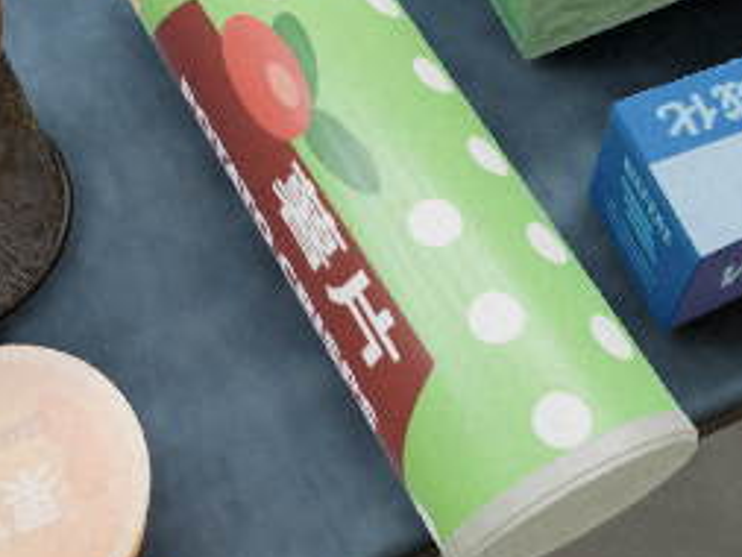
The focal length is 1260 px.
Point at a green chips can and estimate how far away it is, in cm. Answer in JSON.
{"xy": [391, 221], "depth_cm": 30.9}
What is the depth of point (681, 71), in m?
0.40
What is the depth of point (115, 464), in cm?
31.3
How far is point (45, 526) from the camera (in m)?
0.31
